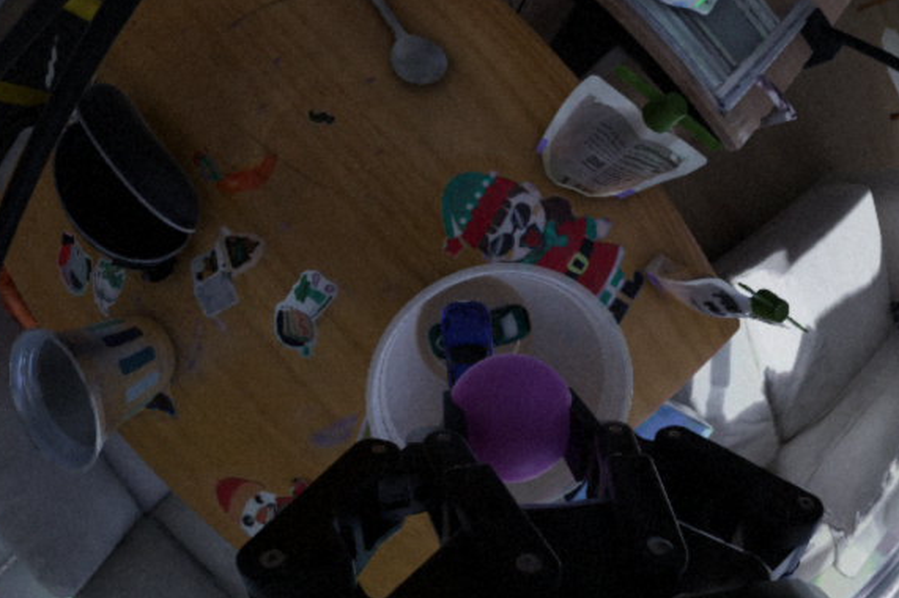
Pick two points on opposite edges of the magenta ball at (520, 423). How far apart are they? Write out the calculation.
Actual size ≈ 4.5 cm
Edges: (497, 355), (538, 475)
Size in the image = √((538 − 497)² + (475 − 355)²) = 127 px
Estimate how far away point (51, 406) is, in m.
0.208
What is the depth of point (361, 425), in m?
0.324
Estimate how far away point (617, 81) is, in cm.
111.8
